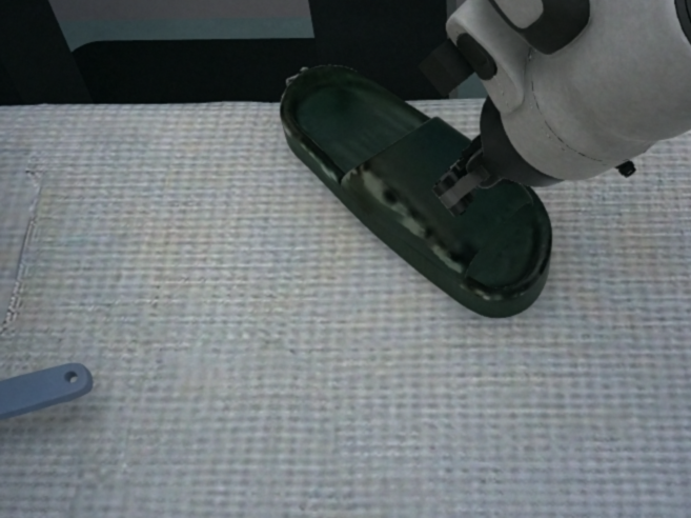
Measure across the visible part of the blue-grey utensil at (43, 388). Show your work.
Physical size ≈ 2.8 cm
Endpoints: (38, 370), (48, 406)
Apparent size = √((48 - 38)² + (406 - 370)²) = 37 px
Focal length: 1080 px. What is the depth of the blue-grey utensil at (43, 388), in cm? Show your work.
Depth = focal length × physical size / apparent size = 1080 × 2.8 / 37 = 81.7 cm
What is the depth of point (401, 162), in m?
0.819
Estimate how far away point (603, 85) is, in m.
0.534
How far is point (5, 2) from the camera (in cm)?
121.1
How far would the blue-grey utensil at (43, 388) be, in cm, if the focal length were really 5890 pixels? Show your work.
Depth = focal length × physical size / apparent size = 5890 × 2.8 / 37 = 445.7 cm
